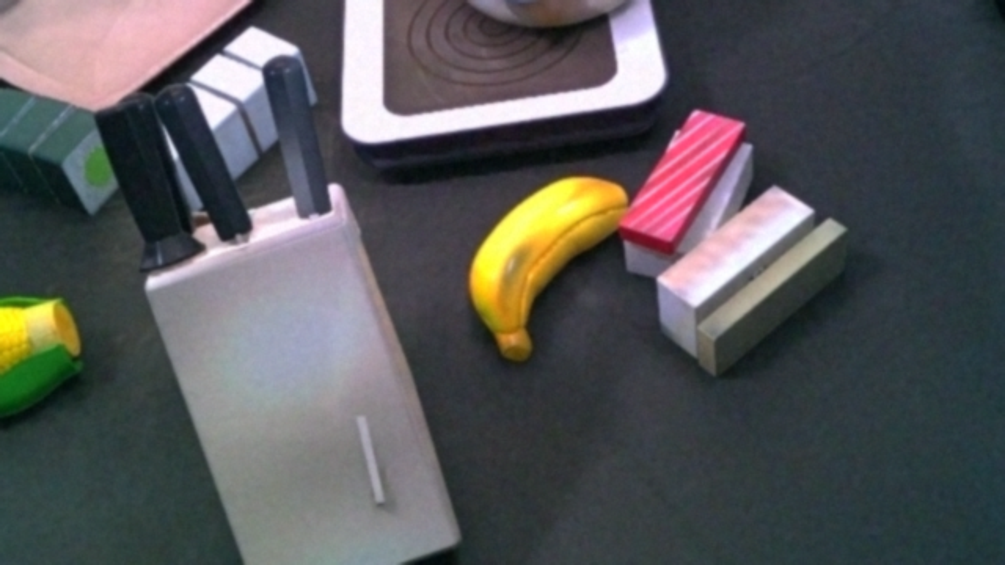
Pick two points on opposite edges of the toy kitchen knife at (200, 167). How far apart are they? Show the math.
Actual span ≈ 1.2 cm
Endpoints: (188, 174), (222, 157)
Span in pixels = √((222 − 188)² + (174 − 157)²) = 38 px
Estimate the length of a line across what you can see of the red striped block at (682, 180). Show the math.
Actual span ≈ 2.6 cm
Endpoints: (658, 164), (708, 198)
Span in pixels = √((708 − 658)² + (198 − 164)²) = 60 px
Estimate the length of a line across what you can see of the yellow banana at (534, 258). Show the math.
Actual span ≈ 8.1 cm
Endpoints: (488, 326), (590, 177)
Span in pixels = √((590 − 488)² + (326 − 177)²) = 181 px
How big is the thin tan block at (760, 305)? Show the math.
Actual span ≈ 8.1 cm
Endpoints: (698, 358), (847, 233)
Span in pixels = √((847 − 698)² + (358 − 233)²) = 194 px
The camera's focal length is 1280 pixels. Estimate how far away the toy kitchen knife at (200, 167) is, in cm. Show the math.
Depth = focal length × actual span / span in pixels = 1280 × 1.2 / 38 = 40.4 cm
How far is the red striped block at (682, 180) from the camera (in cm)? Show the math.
Depth = focal length × actual span / span in pixels = 1280 × 2.6 / 60 = 55.5 cm
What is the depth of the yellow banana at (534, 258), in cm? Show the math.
Depth = focal length × actual span / span in pixels = 1280 × 8.1 / 181 = 57.3 cm
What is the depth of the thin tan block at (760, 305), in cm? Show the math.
Depth = focal length × actual span / span in pixels = 1280 × 8.1 / 194 = 53.4 cm
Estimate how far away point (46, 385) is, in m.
0.548
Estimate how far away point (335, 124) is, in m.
0.649
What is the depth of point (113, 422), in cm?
54.8
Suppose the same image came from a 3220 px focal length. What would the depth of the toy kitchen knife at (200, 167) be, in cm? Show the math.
Depth = focal length × actual span / span in pixels = 3220 × 1.2 / 38 = 101.7 cm
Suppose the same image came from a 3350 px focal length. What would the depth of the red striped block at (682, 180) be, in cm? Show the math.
Depth = focal length × actual span / span in pixels = 3350 × 2.6 / 60 = 145.2 cm
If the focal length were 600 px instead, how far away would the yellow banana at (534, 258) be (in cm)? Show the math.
Depth = focal length × actual span / span in pixels = 600 × 8.1 / 181 = 26.9 cm
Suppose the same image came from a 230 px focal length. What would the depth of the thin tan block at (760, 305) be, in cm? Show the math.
Depth = focal length × actual span / span in pixels = 230 × 8.1 / 194 = 9.6 cm
